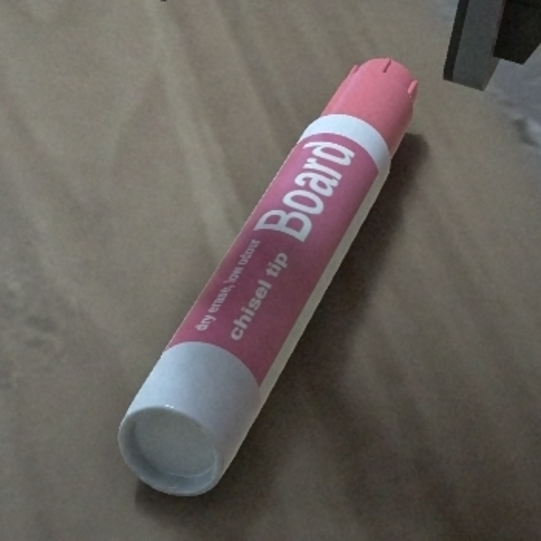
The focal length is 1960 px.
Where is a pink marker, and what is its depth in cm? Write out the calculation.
Pixel: (232, 343)
Edge pixels: (211, 276), (302, 330)
Size in pixels = √((302 - 211)² + (330 - 276)²) = 106 px
Actual size ≈ 1.8 cm
Distance from the camera = focal length · actual size / size in pixels = 1960 · 1.8 / 106 = 33.3 cm
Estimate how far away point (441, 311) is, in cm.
35.7
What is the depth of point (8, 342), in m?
0.34
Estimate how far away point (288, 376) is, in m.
0.34
